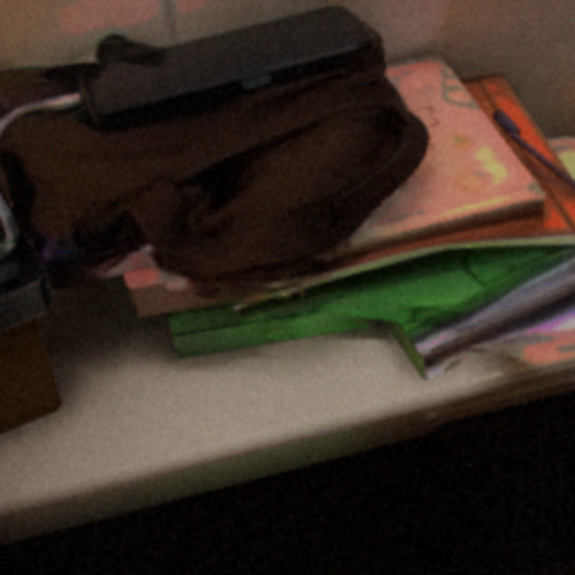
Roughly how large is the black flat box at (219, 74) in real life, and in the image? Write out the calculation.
Physical size ≈ 17.3 cm
Endpoints: (88, 107), (381, 34)
Apparent size = √((381 - 88)² + (107 - 34)²) = 302 px
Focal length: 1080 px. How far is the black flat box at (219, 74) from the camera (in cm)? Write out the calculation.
Depth = focal length · physical size / apparent size = 1080 · 17.3 / 302 = 61.9 cm
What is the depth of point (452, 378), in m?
0.57
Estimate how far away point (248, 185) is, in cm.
56.3
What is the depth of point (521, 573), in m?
0.65
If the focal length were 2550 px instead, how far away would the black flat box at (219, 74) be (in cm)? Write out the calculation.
Depth = focal length · physical size / apparent size = 2550 · 17.3 / 302 = 146.1 cm
